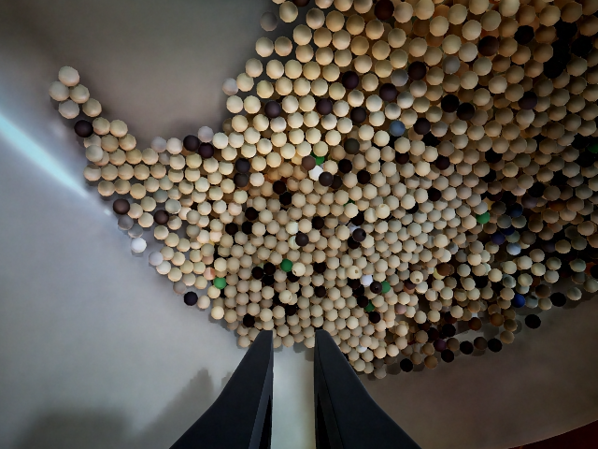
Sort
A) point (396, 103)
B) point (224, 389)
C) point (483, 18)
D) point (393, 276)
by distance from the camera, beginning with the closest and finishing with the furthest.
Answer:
1. point (224, 389)
2. point (483, 18)
3. point (396, 103)
4. point (393, 276)

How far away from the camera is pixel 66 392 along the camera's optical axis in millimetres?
135

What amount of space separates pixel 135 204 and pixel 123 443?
0.269ft

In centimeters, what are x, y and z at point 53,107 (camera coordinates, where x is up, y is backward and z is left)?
(3.7, -13.4, 7.7)

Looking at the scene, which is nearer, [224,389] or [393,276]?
[224,389]

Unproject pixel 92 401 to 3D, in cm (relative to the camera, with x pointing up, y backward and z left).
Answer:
(-5.8, -14.1, 6.8)

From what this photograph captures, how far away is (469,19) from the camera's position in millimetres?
129

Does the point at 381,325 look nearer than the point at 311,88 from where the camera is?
No

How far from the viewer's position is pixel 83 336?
145 millimetres

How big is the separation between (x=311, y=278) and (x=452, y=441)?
95 millimetres

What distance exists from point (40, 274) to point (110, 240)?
26mm

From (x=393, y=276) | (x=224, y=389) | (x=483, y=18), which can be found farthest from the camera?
(x=393, y=276)

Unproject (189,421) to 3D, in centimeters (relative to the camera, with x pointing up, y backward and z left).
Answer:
(-7.7, -16.7, 4.3)

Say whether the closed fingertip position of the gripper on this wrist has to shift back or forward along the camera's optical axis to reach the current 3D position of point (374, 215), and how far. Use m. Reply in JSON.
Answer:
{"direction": "forward", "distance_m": 0.052}

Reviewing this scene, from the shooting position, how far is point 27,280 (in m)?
0.13

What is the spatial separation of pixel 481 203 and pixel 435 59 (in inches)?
2.40

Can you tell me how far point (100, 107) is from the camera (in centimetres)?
13.7

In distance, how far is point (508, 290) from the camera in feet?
0.59

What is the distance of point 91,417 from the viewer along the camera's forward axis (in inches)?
5.46

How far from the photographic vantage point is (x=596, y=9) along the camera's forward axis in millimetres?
122

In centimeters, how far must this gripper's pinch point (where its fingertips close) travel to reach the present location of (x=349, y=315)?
8.4

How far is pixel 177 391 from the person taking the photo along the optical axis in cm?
16.9

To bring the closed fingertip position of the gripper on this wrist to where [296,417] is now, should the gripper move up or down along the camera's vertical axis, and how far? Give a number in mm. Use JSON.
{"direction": "down", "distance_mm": 56}

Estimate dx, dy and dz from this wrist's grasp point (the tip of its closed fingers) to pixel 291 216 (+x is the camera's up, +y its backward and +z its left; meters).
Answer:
(0.035, -0.053, 0.002)

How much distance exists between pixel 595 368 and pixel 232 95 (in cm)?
17.7

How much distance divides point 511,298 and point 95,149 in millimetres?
169
